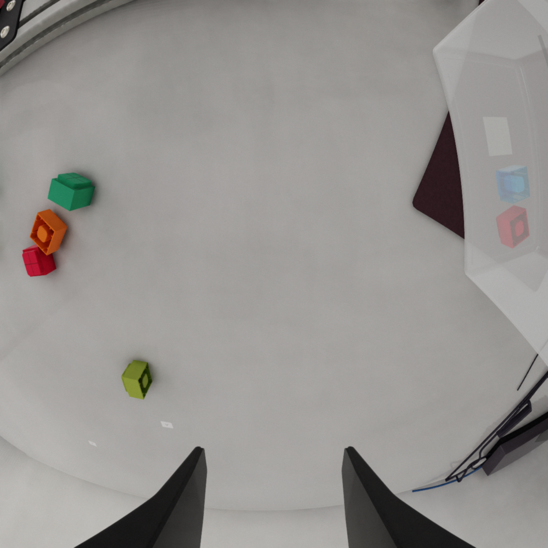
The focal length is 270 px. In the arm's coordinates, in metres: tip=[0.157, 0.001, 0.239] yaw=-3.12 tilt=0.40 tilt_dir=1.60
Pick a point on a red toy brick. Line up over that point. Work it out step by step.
Red toy brick: at (31, 256)
Where the gripper would land: (273, 273)
Offset right in the image ~ -0.254 m
Offset up in the image ~ 0.030 m
Image right, in the arm's axes = (cos(yaw), sin(yaw)) = (cos(-3.12), sin(-3.12)) = (-1.000, -0.022)
Image up, in the arm's axes = (-sin(yaw), cos(yaw)) = (0.022, -1.000)
Move = offset right * image right + offset up * image up = -0.254 * (-1.000, -0.022) + 0.030 * (0.022, -1.000) = (0.255, -0.024) m
Goal = tip + move = (0.157, 0.001) + (0.255, -0.024) = (0.412, -0.023) m
Length of the move = sqrt(0.255**2 + (-0.024)**2) = 0.256 m
Lined up to begin with (within 0.02 m)? 0.256 >= 0.02, so no
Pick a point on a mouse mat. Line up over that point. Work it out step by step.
Mouse mat: at (439, 189)
Where the gripper would land: (273, 273)
Offset right in the image ~ 0.151 m
Offset up in the image ~ 0.083 m
Image right, in the arm's axes = (cos(yaw), sin(yaw)) = (cos(-3.12), sin(-3.12)) = (-1.000, -0.022)
Image up, in the arm's axes = (-sin(yaw), cos(yaw)) = (0.022, -1.000)
Move = offset right * image right + offset up * image up = 0.151 * (-1.000, -0.022) + 0.083 * (0.022, -1.000) = (-0.149, -0.086) m
Goal = tip + move = (0.157, 0.001) + (-0.149, -0.086) = (0.008, -0.085) m
Length of the move = sqrt((-0.149)**2 + (-0.086)**2) = 0.172 m
Lined up to begin with (within 0.02 m)? 0.172 >= 0.02, so no
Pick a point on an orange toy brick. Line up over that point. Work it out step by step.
Orange toy brick: at (55, 228)
Where the gripper would land: (273, 273)
Offset right in the image ~ -0.209 m
Offset up in the image ~ 0.055 m
Image right, in the arm's axes = (cos(yaw), sin(yaw)) = (cos(-3.12), sin(-3.12)) = (-1.000, -0.022)
Image up, in the arm's axes = (-sin(yaw), cos(yaw)) = (0.022, -1.000)
Move = offset right * image right + offset up * image up = -0.209 * (-1.000, -0.022) + 0.055 * (0.022, -1.000) = (0.210, -0.050) m
Goal = tip + move = (0.157, 0.001) + (0.210, -0.050) = (0.367, -0.049) m
Length of the move = sqrt(0.210**2 + (-0.050)**2) = 0.216 m
Lined up to begin with (within 0.02 m)? 0.216 >= 0.02, so no
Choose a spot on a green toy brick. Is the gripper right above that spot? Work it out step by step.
Green toy brick: at (64, 195)
Where the gripper would land: (273, 273)
Offset right in the image ~ -0.179 m
Offset up in the image ~ 0.086 m
Image right, in the arm's axes = (cos(yaw), sin(yaw)) = (cos(-3.12), sin(-3.12)) = (-1.000, -0.022)
Image up, in the arm's axes = (-sin(yaw), cos(yaw)) = (0.022, -1.000)
Move = offset right * image right + offset up * image up = -0.179 * (-1.000, -0.022) + 0.086 * (0.022, -1.000) = (0.181, -0.082) m
Goal = tip + move = (0.157, 0.001) + (0.181, -0.082) = (0.338, -0.081) m
Length of the move = sqrt(0.181**2 + (-0.082)**2) = 0.199 m
Lined up (within 0.02 m)? 0.199 >= 0.02, so no
